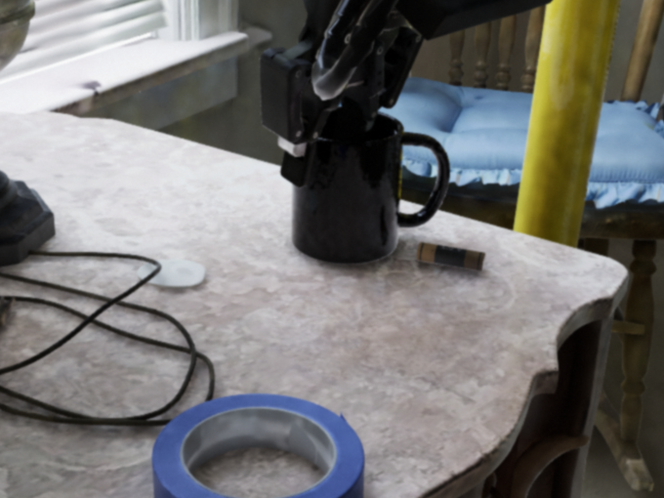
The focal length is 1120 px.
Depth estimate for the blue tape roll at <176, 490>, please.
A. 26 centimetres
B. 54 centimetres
B.
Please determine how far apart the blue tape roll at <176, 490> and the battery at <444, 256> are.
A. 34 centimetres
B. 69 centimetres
A.
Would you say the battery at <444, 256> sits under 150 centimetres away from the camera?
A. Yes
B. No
A.
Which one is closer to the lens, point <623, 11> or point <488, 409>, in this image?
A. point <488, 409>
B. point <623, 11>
A.
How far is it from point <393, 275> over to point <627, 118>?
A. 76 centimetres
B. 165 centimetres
A.
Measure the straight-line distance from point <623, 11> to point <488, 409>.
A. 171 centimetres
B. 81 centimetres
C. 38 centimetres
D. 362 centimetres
A.
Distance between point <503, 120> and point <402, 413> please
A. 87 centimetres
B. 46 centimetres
A.
